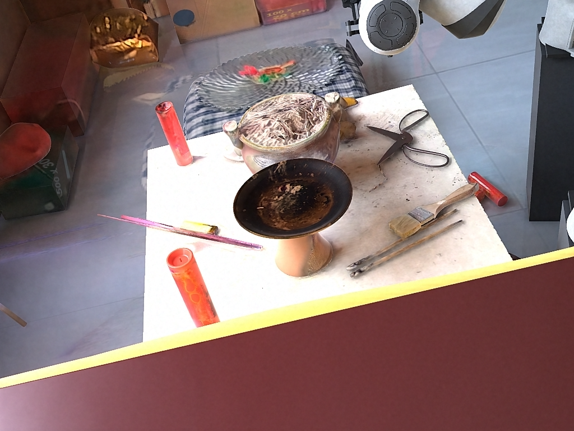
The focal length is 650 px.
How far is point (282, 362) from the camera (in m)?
0.53
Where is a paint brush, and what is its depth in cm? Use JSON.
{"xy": [409, 223], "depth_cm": 110.8}
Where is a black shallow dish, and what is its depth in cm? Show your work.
Position in the image: (265, 204)
Edges: (233, 213), (351, 184)
Size in pixels = sqrt((351 - 233)^2 + (213 - 184)^2) = 122 px
Actual size: about 19.1 cm
Depth = focal length * actual size / size in pixels = 650 * 19.1 / 122 = 101.8 cm
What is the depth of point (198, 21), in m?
2.95
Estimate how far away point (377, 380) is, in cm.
50.5
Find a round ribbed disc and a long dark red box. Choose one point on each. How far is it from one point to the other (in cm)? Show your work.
Round ribbed disc: pixel (249, 89), depth: about 210.1 cm
Long dark red box: pixel (53, 70), depth: about 253.3 cm
Gap in the image plane: about 80.2 cm
Depth gap = 253.3 - 210.1 = 43.2 cm
Straight-line distance = sqrt(gap in the image plane^2 + depth gap^2) = sqrt(80.2^2 + 43.2^2) = 91.1 cm
